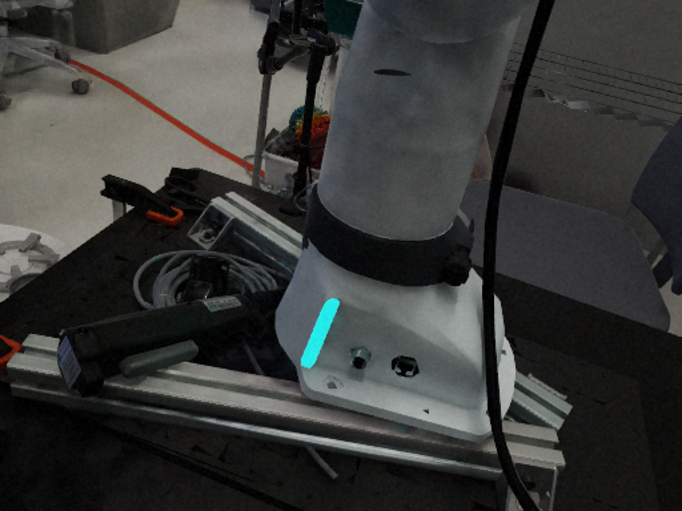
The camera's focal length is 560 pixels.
shallower of the black cylinder at <75, 354> and pixel <426, 25>: Pixel <426, 25>
farther of pixel <273, 156> and pixel <184, 346>: Pixel <273, 156>
lens-to-pixel <369, 59> distance: 384 millimeters
excess range of pixel <81, 419> relative to pixel <380, 61>: 87 millimeters
pixel <131, 473> range from camera: 445 millimeters
